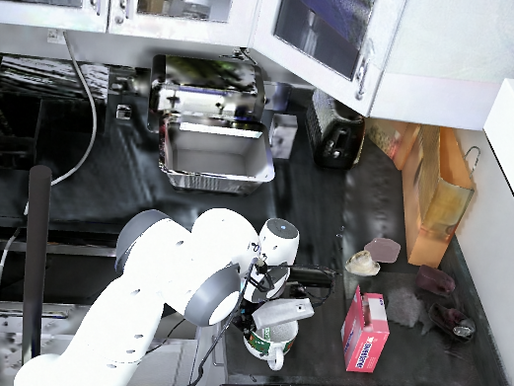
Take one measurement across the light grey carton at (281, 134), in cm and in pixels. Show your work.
Real span ≈ 14.0 cm
Opposite edges: (276, 157), (287, 114)
Span in the image = sqrt((287 - 276)^2 + (157 - 114)^2) = 44 px
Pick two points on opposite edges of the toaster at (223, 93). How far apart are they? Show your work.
Real span ≈ 35.0 cm
Opposite edges: (147, 93), (265, 93)
Span in the image = 265 - 147 = 118 px
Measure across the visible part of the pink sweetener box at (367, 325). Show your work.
Real span ≈ 19.8 cm
Opposite edges: (350, 371), (379, 294)
Span in the image = sqrt((379 - 350)^2 + (371 - 294)^2) = 82 px
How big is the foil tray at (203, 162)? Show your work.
Real span ≈ 32.5 cm
Opposite edges: (159, 151), (272, 160)
Span in the image = sqrt((272 - 159)^2 + (160 - 151)^2) = 113 px
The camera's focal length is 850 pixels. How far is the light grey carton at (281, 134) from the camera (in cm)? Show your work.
Depth = focal length * real span / span in the image = 850 * 14.0 / 44 = 270.5 cm
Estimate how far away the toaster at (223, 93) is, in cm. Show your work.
Depth = focal length * real span / span in the image = 850 * 35.0 / 118 = 252.1 cm
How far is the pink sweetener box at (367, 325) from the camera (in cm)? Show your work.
Depth = focal length * real span / span in the image = 850 * 19.8 / 82 = 205.2 cm
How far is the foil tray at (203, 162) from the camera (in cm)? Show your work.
Depth = focal length * real span / span in the image = 850 * 32.5 / 113 = 244.5 cm
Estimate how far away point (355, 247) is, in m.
2.40
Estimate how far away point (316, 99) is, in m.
2.70
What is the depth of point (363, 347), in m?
2.00
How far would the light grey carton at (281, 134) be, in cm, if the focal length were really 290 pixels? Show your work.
Depth = focal length * real span / span in the image = 290 * 14.0 / 44 = 92.3 cm
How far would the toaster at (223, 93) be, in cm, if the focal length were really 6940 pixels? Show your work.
Depth = focal length * real span / span in the image = 6940 * 35.0 / 118 = 2058.5 cm
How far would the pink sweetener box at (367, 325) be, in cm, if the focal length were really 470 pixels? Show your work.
Depth = focal length * real span / span in the image = 470 * 19.8 / 82 = 113.5 cm
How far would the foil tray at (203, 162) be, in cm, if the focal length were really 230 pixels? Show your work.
Depth = focal length * real span / span in the image = 230 * 32.5 / 113 = 66.2 cm
